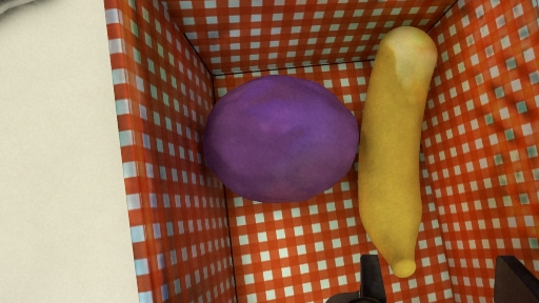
Where does the toy banana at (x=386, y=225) sit relative to the end effector, in its frame, along all three axes?

Left: 1.4 centimeters, then up: 0.4 centimeters, then forward: 4.6 centimeters.

Must the end effector translate rightward to align with the purple toy at (x=295, y=121)?

No.

How far does the TCP still need to travel forward to reach the level of the purple toy at (x=295, y=121)?

3.2 centimeters.

How far ahead of the fingertips, along the approach axis, is the point at (x=532, y=266)?

3.5 centimeters.

